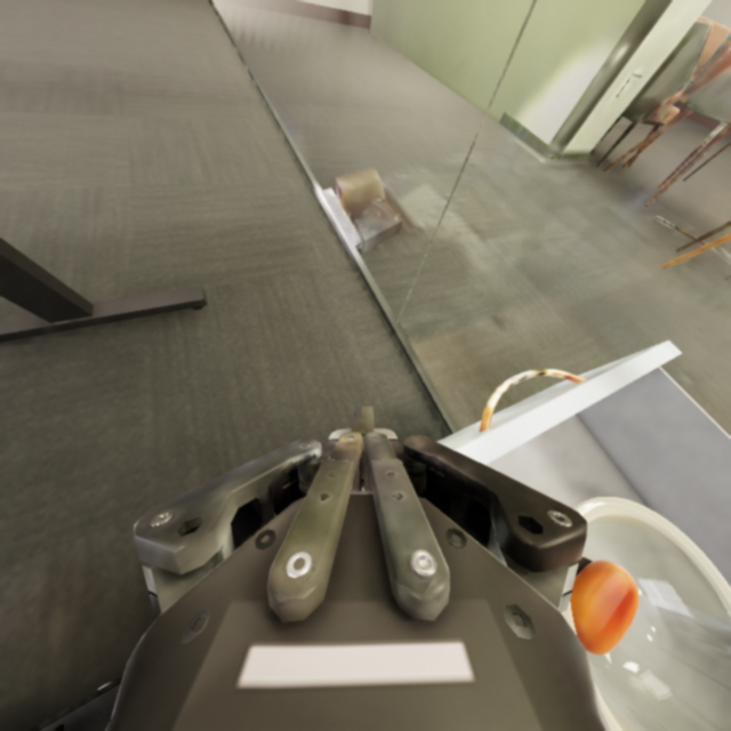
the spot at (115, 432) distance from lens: 53 cm.
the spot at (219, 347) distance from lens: 66 cm.
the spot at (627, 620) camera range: 19 cm.
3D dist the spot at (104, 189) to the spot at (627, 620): 171 cm.
